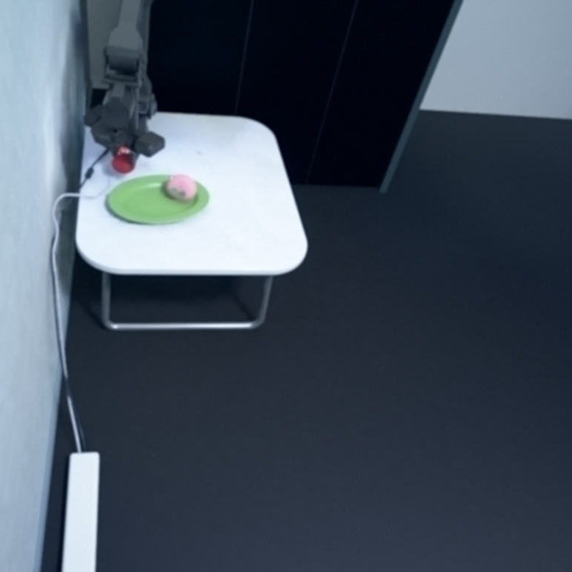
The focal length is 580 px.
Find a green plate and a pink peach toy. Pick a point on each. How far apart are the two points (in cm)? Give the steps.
Green plate: at (139, 198), depth ≈ 130.4 cm
Pink peach toy: at (181, 189), depth ≈ 128.8 cm
Difference in the image plane ≈ 9.7 cm
Depth difference = 130.4 − 128.8 = 1.6 cm
Straight-line distance = √(difference in the image plane² + depth difference²) = √(9.7² + 1.6²) = 9.8 cm
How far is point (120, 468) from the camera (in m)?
1.216
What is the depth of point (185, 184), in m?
1.282
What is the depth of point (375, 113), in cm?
180.1
